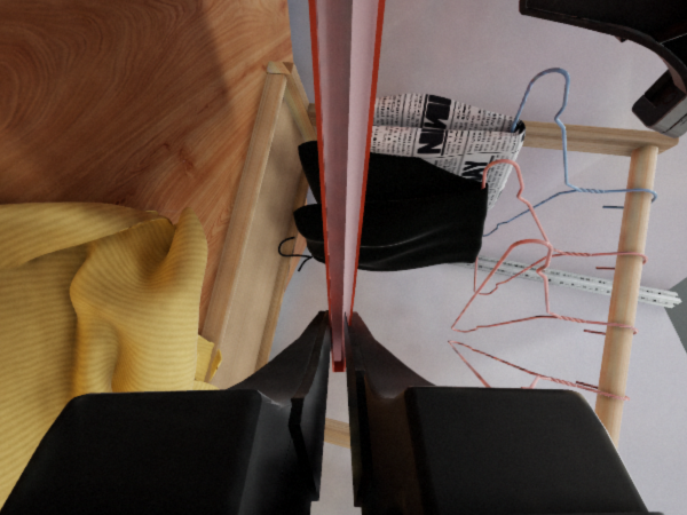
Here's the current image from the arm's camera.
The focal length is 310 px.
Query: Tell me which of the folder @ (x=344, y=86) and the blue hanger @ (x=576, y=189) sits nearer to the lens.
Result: folder
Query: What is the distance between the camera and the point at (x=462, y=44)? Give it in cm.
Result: 51.1
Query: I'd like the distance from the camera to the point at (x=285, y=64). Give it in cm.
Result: 44.3
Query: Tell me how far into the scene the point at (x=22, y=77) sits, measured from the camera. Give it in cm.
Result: 18.2
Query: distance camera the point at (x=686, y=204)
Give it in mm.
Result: 604
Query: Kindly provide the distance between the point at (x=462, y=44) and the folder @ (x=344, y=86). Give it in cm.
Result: 59.2
